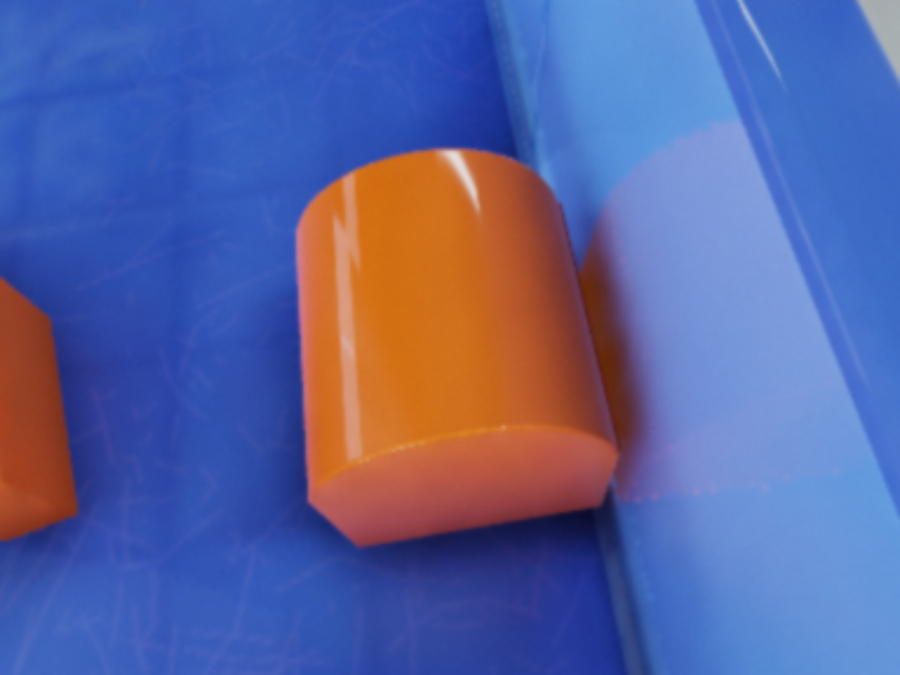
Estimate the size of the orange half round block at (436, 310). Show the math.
Physical size ~ 4.3 cm
Endpoints: (409, 152), (473, 526)
Size in pixels = sqrt((473 - 409)**2 + (526 - 152)**2) = 379 px
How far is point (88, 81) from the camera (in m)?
0.129
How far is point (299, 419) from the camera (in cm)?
10.0
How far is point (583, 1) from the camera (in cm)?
7.6
